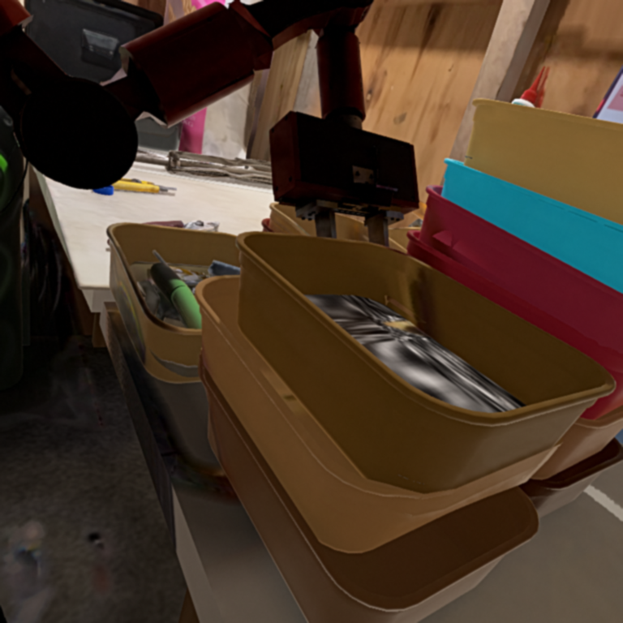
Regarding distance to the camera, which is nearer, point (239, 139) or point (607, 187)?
point (607, 187)

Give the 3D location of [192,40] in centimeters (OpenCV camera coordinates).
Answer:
(-9.9, -22.5, 38.9)

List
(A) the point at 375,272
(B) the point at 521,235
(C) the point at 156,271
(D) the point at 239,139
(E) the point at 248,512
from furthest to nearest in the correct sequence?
(D) the point at 239,139, (C) the point at 156,271, (A) the point at 375,272, (B) the point at 521,235, (E) the point at 248,512

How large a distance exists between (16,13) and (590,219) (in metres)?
0.37

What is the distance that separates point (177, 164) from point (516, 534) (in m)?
1.06

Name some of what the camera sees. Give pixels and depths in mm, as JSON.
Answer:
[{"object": "turquoise tub", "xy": [545, 216], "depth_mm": 301}]

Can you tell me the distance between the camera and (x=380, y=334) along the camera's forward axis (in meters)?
0.33

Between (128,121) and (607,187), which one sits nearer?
(607,187)

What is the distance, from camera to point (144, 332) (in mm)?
372

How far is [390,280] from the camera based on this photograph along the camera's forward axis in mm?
388

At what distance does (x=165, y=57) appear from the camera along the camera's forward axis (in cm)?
38.2

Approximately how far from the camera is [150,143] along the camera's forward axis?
128.0cm

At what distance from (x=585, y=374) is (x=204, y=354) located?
0.24 metres

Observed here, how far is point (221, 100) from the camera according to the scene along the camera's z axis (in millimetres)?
1284

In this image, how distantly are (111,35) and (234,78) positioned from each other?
4.124 feet

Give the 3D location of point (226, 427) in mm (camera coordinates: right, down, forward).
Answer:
(-56, 76, 308)

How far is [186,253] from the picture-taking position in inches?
20.83

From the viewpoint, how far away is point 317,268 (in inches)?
14.26
